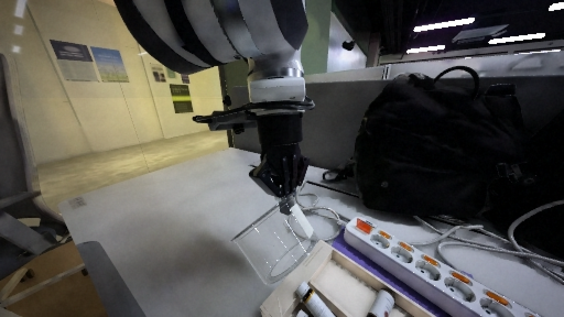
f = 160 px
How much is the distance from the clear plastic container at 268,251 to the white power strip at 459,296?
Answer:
Around 35.8 centimetres.
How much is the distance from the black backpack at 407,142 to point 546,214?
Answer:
Around 35.5 centimetres.
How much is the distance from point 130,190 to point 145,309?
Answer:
Around 51.8 centimetres.
